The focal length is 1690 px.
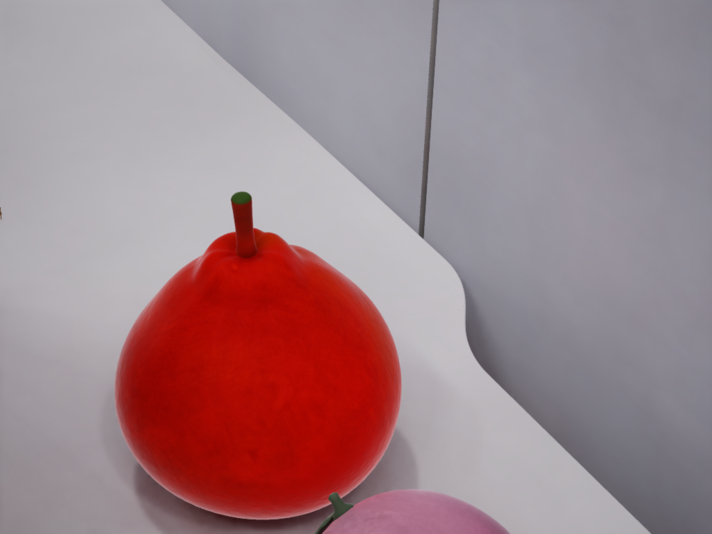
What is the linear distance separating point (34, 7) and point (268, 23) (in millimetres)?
147

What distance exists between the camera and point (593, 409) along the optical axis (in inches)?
22.42

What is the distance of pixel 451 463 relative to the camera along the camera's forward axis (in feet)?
1.755

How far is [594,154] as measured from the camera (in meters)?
0.531

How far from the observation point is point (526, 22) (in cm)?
54.7

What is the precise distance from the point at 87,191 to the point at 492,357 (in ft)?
0.573

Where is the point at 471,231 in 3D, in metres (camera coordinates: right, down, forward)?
(0.042, -0.013, 0.613)

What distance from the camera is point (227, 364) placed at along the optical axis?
47.1 centimetres

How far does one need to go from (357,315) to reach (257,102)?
0.257m

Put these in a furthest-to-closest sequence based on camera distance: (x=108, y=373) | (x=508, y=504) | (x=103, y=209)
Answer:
(x=103, y=209) > (x=108, y=373) > (x=508, y=504)

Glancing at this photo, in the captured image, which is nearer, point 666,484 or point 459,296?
point 666,484

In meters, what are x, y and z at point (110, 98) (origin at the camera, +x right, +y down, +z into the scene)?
(-0.106, -0.073, 0.731)

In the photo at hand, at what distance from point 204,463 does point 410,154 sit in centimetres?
20.0

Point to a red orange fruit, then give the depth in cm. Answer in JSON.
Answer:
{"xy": [286, 399], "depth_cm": 47.1}

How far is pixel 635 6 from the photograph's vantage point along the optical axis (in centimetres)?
49.3

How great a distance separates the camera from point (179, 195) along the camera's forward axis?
0.665 metres

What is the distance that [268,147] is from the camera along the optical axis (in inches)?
27.50
